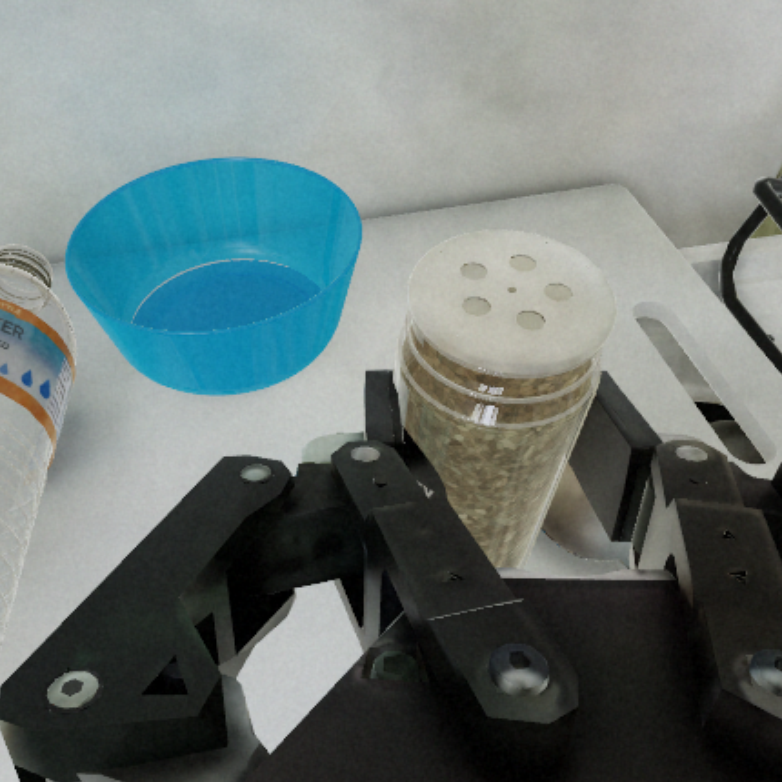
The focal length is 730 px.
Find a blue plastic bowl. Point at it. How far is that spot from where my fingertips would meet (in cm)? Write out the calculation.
Where the fingertips would meet: pixel (479, 406), depth ≈ 17.1 cm
Blue plastic bowl: pixel (290, 304), depth ≈ 34.0 cm
Forward = object depth - fingertip depth = 34.0 - 17.1 = 16.9 cm
Right of the fingertips ≈ -5.7 cm
Down from the fingertips ≈ -5.6 cm
Distance = sqrt(forward^2 + right^2 + down^2) = sqrt(16.9^2 + (-5.7)^2 + (-5.6)^2) = 18.7 cm
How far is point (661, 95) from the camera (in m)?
0.371
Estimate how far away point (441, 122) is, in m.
0.356
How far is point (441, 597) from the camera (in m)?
0.088
